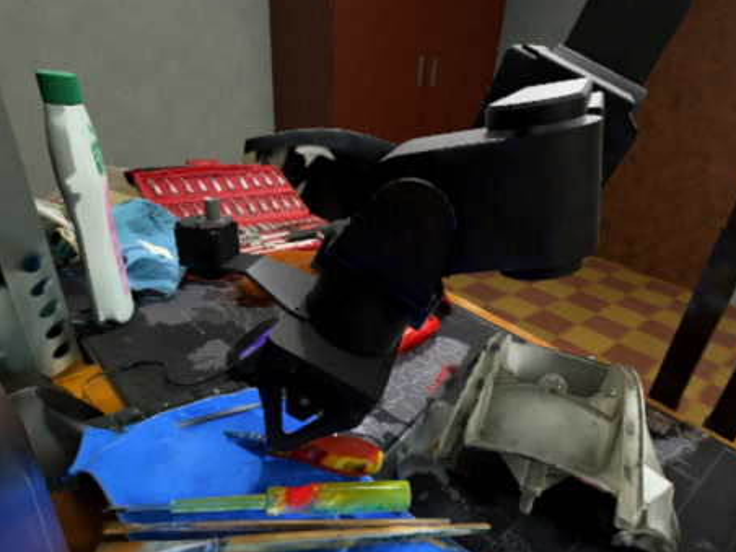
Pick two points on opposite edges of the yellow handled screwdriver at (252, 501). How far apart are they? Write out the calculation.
True size ≈ 17.7 cm
Opposite edges: (102, 508), (409, 495)
Size in pixels = √((409 - 102)² + (508 - 495)²) = 307 px
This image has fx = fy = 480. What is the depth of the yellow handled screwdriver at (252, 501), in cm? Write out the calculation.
Distance = focal length × true size / size in pixels = 480 × 17.7 / 307 = 27.7 cm
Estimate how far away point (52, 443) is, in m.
0.291
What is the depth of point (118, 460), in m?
0.301
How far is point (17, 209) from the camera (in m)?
0.359
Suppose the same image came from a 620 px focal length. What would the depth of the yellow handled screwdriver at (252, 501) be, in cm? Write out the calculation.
Distance = focal length × true size / size in pixels = 620 × 17.7 / 307 = 35.7 cm
